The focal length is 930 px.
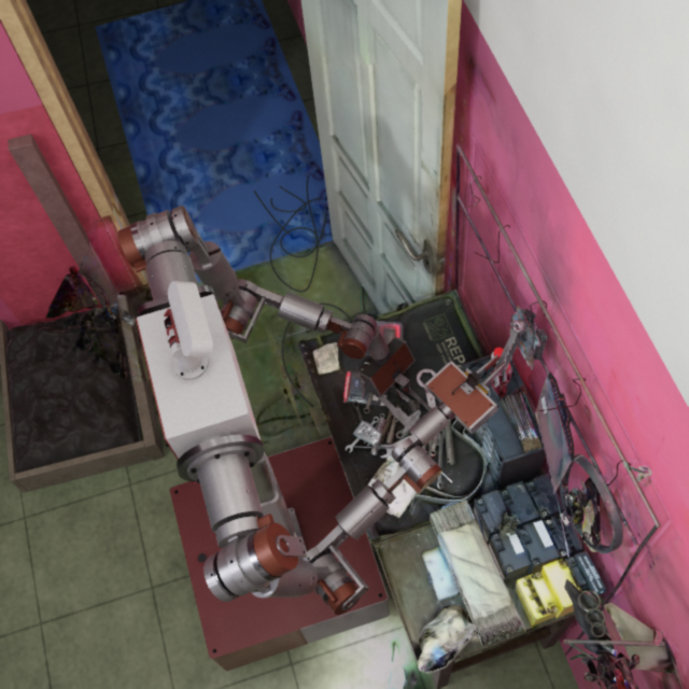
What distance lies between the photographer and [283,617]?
114.00 inches

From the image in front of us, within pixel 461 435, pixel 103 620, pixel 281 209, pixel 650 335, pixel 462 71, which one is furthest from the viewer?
pixel 281 209

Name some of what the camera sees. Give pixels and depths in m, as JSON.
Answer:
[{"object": "long metal rod", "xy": [574, 365], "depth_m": 1.955}]

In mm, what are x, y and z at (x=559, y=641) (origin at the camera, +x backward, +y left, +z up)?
(-3114, -717, -990)

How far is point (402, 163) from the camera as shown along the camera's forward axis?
2.612m

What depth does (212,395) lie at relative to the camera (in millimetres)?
1819

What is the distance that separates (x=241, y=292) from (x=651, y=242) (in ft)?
3.913

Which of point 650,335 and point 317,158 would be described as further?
point 317,158

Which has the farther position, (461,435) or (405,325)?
(405,325)

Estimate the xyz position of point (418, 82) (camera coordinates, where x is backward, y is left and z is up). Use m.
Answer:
(-2.219, -0.175, 0.623)

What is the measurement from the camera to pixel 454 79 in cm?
208.3

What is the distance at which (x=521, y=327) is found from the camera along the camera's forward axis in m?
2.056

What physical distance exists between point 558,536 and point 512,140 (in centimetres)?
101.9

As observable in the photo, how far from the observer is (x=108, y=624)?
3233 mm

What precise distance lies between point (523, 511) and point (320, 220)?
189.7cm

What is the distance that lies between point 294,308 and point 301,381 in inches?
47.67

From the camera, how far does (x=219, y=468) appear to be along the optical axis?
179.9 cm

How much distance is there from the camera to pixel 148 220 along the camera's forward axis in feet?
6.836
